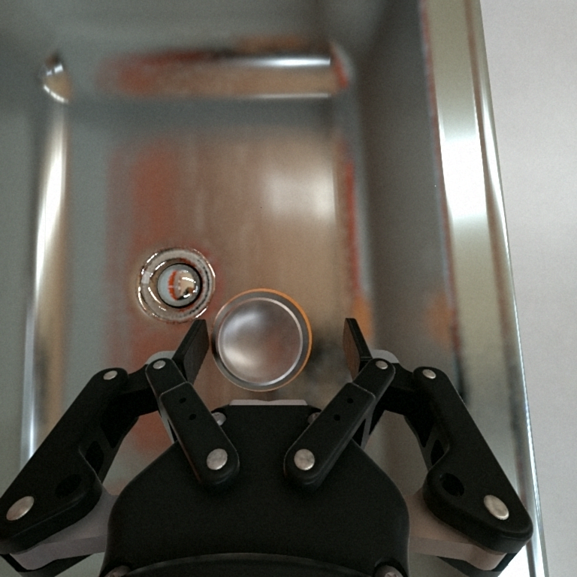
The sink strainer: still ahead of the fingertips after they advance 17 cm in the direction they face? no
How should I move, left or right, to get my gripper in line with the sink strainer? left
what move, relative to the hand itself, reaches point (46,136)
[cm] left: 21.2 cm, up: 11.6 cm and forward: 12.6 cm
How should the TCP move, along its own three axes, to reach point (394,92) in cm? right: 7.9 cm, up: 13.8 cm and forward: 6.9 cm
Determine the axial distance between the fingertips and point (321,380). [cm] approx. 2.7 cm
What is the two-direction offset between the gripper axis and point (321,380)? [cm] right: 3.8 cm and down: 8.1 cm
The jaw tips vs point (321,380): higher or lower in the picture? higher
